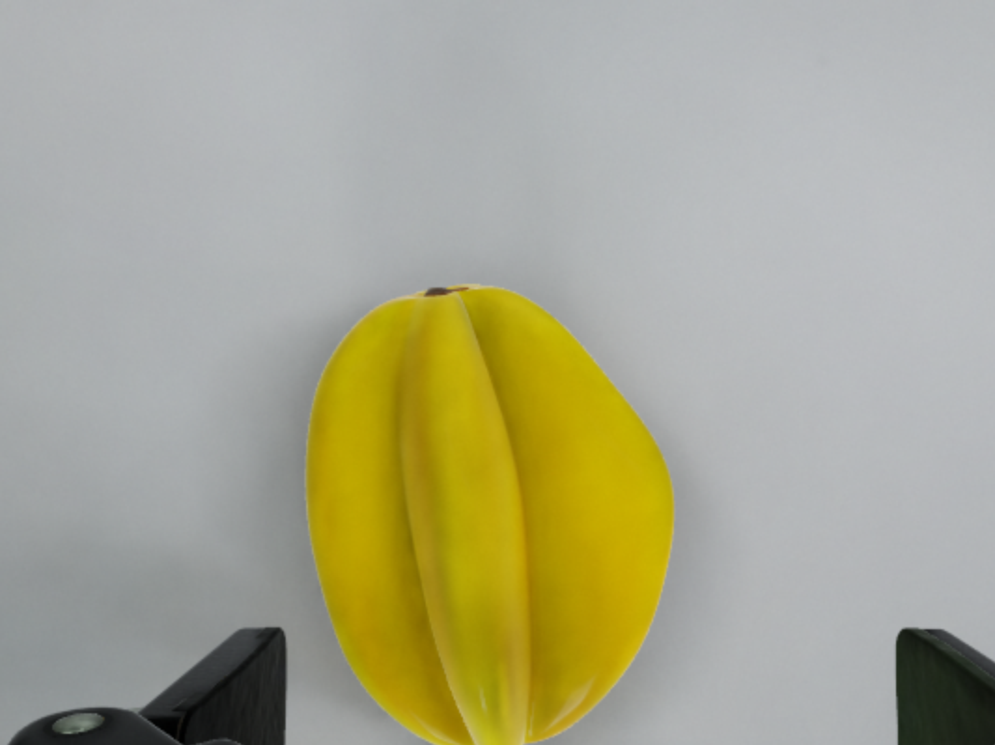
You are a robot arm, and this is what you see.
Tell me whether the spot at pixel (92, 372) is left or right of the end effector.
left
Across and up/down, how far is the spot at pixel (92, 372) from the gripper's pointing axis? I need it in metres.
left 0.122 metres / up 0.045 metres
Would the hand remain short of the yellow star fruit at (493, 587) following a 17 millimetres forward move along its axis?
yes
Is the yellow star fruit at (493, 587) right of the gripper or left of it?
left
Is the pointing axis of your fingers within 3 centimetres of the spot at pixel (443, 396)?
no
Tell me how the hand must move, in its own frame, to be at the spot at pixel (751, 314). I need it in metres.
right 0.046 metres / up 0.059 metres / forward 0.103 metres
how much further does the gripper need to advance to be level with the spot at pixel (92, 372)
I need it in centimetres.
about 10.0 centimetres
